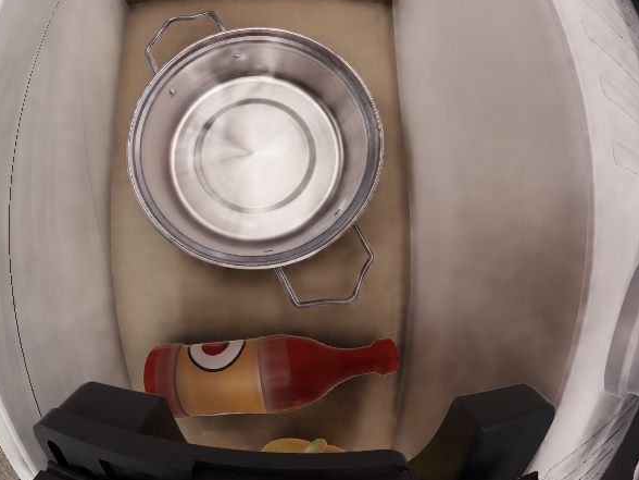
**What depth does the camera see the red bottle located at [179, 379] at?**
96mm

**Report the depth value at the silver metal container located at [261, 193].**
129mm

**Which is further into the scene, pixel [41, 303] or pixel [380, 426]?**
pixel [380, 426]

**Assess if pixel [478, 74] is at a larger distance from the camera than pixel [317, 360].**
no

**Estimate how far from the lens pixel [260, 439] is.**
136mm

**I'd like the distance from the camera to pixel [263, 152].**
128mm

**Need depth of pixel [166, 342] from the camera.**
123mm

